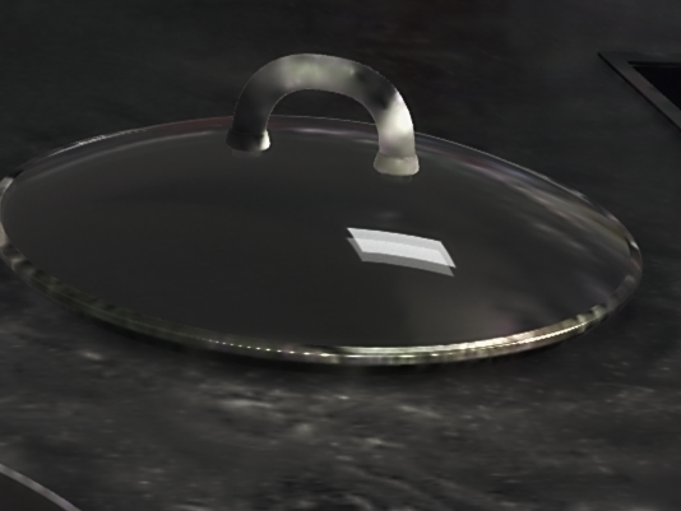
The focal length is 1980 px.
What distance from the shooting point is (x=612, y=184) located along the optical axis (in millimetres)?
830

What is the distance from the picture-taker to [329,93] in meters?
0.918

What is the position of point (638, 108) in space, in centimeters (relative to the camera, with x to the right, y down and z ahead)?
(14.1, -6.9, 93.7)

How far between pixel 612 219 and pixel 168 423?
0.785 ft

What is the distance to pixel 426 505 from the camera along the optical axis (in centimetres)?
55.4

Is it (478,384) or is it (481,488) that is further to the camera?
(478,384)

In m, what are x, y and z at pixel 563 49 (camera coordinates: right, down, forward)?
(0.115, -0.107, 1.028)

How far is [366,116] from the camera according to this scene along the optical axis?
2.919ft

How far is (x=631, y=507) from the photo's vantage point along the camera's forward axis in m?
0.562

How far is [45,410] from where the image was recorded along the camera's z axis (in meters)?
0.589

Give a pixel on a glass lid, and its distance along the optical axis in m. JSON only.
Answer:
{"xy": [381, 277], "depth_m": 0.649}

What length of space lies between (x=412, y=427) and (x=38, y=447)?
11.3 cm

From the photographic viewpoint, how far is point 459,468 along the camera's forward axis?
0.576 metres

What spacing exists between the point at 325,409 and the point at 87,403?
0.237 feet

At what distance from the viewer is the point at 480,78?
0.963m

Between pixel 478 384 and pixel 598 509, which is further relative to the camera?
pixel 478 384

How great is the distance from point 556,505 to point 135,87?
40.3 cm
